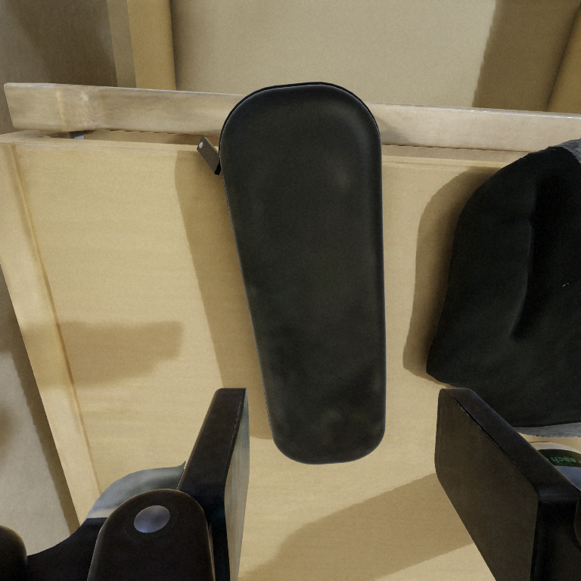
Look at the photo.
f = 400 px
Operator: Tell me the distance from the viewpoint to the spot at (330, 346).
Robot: Somewhere near 0.172 meters.
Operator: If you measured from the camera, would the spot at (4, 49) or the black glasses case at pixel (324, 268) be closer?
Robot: That's the black glasses case at pixel (324, 268).
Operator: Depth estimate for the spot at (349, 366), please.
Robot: 0.177 meters or so.
